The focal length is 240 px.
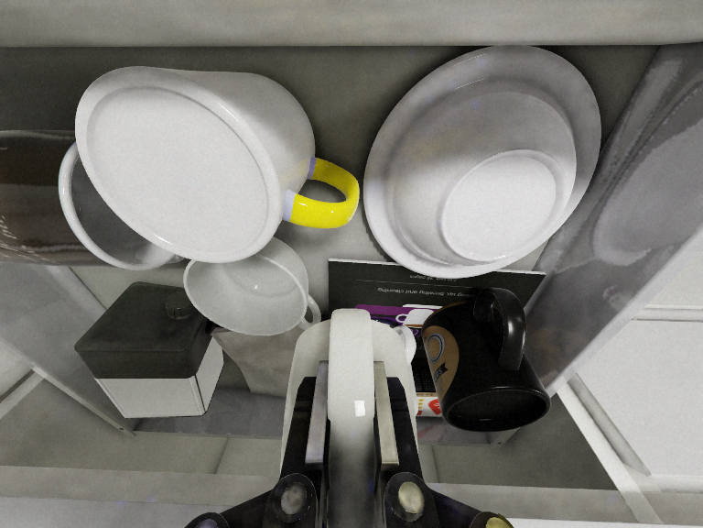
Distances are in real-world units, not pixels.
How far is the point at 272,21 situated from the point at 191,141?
0.054 meters

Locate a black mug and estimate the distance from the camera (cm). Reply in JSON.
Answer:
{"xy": [479, 381], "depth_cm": 19.2}

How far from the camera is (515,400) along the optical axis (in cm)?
21.2

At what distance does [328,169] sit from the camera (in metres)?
0.173

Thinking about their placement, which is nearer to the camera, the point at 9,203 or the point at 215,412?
the point at 9,203

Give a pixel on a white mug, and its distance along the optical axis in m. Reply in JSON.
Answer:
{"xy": [190, 133], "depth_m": 0.091}

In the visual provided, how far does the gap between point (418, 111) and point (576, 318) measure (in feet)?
0.707

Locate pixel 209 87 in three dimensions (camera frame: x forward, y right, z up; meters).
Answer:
(0.085, -0.050, 0.061)

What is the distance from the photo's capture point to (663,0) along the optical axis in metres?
0.067

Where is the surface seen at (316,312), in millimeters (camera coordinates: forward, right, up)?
(246, -36, -49)

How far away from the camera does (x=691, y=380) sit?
25.3cm

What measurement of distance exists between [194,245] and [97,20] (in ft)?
0.286

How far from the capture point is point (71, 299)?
0.268m

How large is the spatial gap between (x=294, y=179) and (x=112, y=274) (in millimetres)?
271

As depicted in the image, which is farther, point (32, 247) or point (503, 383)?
point (503, 383)

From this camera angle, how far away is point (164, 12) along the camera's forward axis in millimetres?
78

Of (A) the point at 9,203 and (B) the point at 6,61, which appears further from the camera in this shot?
(B) the point at 6,61

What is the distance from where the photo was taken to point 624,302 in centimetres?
17.4

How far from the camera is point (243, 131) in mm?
89
